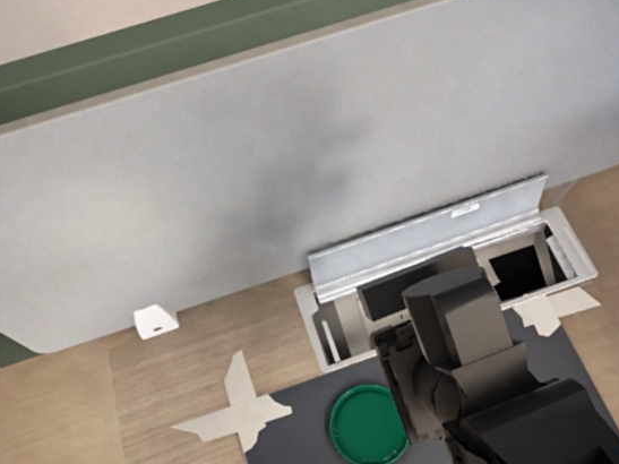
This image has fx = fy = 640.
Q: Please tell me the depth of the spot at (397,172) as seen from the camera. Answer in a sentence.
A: Relative to the camera, the spot at (397,172) sits at a depth of 668 mm.
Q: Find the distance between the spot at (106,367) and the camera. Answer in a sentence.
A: In camera coordinates, the spot at (106,367) has a depth of 780 mm.
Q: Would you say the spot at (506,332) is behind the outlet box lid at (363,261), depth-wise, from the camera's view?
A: No
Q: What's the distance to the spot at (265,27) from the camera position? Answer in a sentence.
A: From the lens, the spot at (265,27) is about 454 mm away.
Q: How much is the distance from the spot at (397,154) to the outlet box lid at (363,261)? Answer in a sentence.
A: The Euclidean distance from the spot at (397,154) to the outlet box lid at (363,261) measures 195 mm.
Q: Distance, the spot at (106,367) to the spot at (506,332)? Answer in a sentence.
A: The Euclidean distance from the spot at (106,367) to the spot at (506,332) measures 546 mm.
